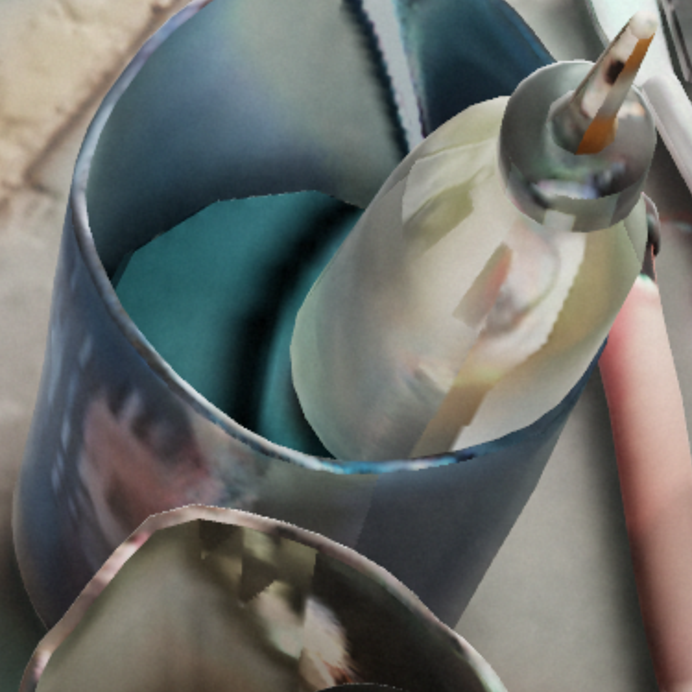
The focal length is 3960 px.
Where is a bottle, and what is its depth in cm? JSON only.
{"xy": [521, 185], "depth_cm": 64.0}
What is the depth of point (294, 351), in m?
0.739
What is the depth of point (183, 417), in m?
0.702
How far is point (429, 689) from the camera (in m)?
0.678
